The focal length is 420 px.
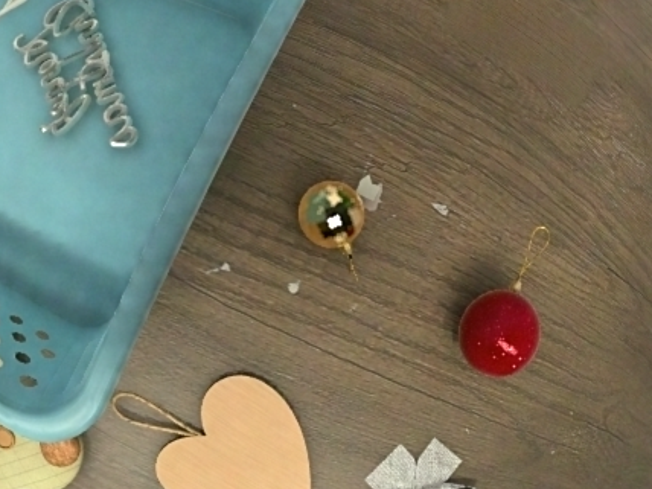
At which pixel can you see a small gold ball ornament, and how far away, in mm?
[329,206], 178 mm

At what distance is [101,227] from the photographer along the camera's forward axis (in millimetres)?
176

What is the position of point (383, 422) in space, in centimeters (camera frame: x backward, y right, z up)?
(-20.7, 3.3, -9.2)

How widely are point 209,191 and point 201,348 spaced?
7.4 centimetres

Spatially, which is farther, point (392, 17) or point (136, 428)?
point (392, 17)

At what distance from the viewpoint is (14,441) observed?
0.142 metres

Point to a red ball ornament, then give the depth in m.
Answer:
(504, 314), 0.186 m

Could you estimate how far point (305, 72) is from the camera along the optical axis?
0.211m

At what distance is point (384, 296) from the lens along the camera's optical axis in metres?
0.212

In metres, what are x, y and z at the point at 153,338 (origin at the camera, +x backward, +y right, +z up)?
(-0.180, -0.079, -0.045)

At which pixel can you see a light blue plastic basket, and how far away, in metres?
(49, 209), 0.169 metres

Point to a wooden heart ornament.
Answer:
(241, 444)

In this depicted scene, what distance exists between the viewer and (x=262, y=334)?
7.64 inches

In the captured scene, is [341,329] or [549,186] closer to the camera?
[341,329]

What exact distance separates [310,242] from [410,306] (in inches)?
2.46

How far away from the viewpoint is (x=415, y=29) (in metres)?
0.232

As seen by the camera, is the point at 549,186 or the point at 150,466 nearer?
the point at 150,466

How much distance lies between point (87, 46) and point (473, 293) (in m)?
0.247

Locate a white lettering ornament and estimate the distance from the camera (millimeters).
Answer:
[58,108], 169 millimeters

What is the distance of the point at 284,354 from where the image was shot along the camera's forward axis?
0.196m

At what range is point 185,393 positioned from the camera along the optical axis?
0.182m

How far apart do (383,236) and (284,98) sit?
86 millimetres
